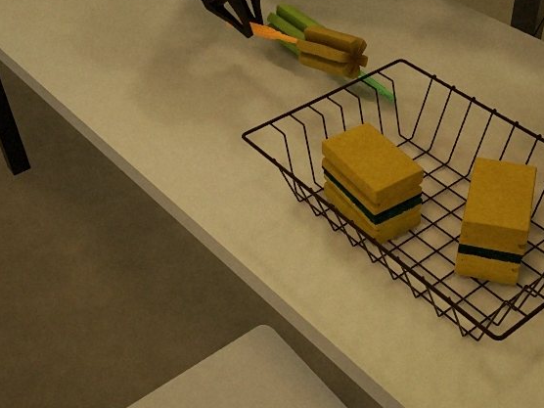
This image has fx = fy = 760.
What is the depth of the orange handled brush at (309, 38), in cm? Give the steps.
Actual size ≈ 5.2 cm
Opposite edges: (302, 64), (313, 25)
Size in pixels = √((313 − 302)² + (64 − 25)²) = 41 px
Distance = focal length × actual size / size in pixels = 760 × 5.2 / 41 = 96.4 cm
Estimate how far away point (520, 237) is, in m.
0.736
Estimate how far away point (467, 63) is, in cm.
110.4
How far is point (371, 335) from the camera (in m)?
0.745
